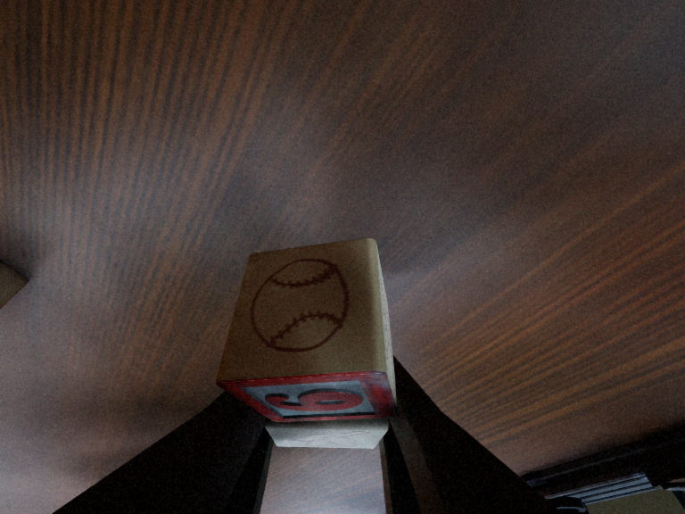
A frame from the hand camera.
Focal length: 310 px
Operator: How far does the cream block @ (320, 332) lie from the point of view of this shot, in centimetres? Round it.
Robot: Close to 5 cm.
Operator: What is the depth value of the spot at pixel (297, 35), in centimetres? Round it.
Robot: Somewhere near 8 cm.
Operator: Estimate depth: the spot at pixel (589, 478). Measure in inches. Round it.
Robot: I'd say 10 in.
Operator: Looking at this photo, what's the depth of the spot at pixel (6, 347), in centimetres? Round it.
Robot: Approximately 16 cm.
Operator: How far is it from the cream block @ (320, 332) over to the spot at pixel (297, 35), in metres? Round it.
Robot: Roughly 0.07 m.
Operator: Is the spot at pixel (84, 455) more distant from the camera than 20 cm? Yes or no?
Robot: yes
